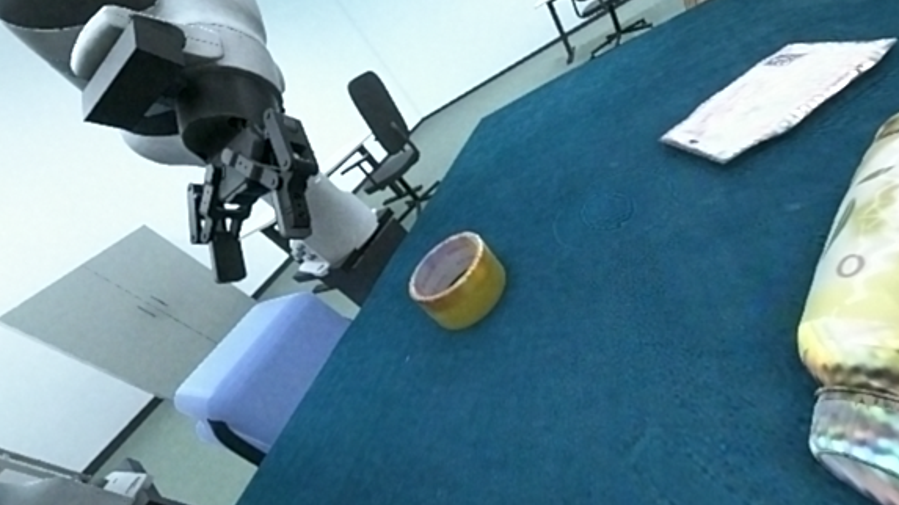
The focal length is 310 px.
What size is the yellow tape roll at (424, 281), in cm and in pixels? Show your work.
True size ≈ 8.3 cm
Edges: (428, 312), (490, 251)
Size in the image = sqrt((490 - 428)^2 + (312 - 251)^2) = 87 px
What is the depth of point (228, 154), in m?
0.255
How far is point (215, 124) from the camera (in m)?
0.255
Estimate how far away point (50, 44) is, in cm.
25.0
